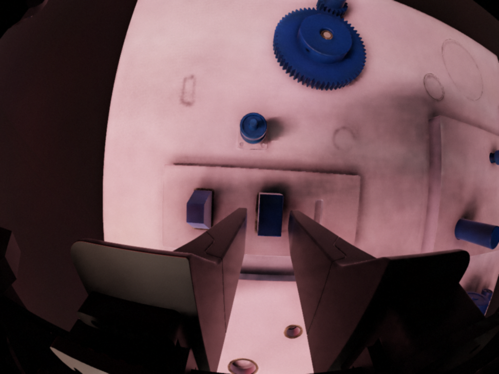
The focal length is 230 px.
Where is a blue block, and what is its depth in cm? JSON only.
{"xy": [203, 211], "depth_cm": 11.1}
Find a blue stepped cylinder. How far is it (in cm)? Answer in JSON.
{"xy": [254, 121], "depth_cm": 10.2}
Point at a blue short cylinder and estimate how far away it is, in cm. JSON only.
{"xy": [472, 235], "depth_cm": 10.3}
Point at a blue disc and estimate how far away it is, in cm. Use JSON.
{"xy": [334, 57], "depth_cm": 11.4}
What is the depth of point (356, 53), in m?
0.123
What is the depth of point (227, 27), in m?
0.133
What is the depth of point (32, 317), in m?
0.037
